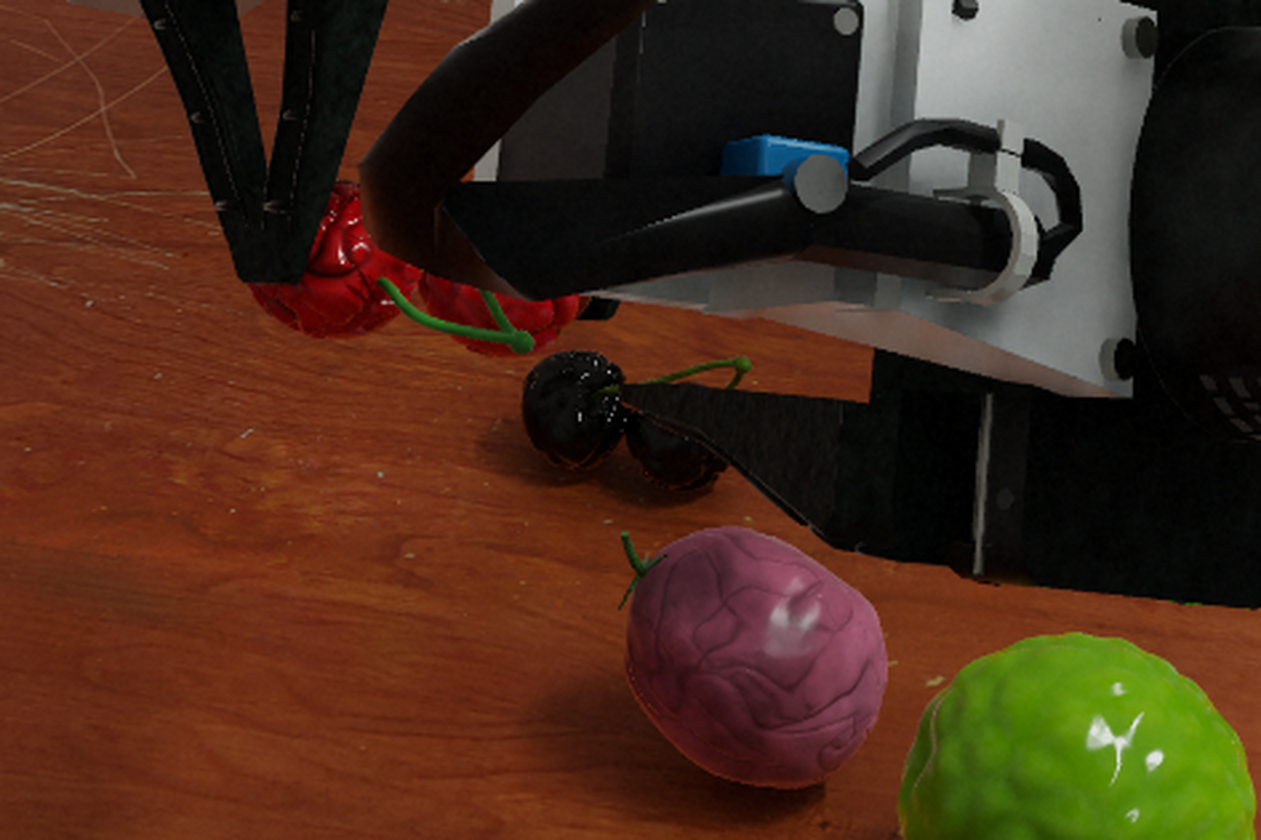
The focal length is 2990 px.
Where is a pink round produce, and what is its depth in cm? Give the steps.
Location: (811, 678)
Opposite edges: (624, 658), (887, 658)
Size in pixels = 887 - 624 = 263 px
Actual size ≈ 5.8 cm
Distance from the camera = focal length * actual size / size in pixels = 2990 * 5.8 / 263 = 65.9 cm
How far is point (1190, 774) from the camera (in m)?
0.59
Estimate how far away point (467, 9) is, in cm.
107.5
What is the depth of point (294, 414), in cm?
81.9
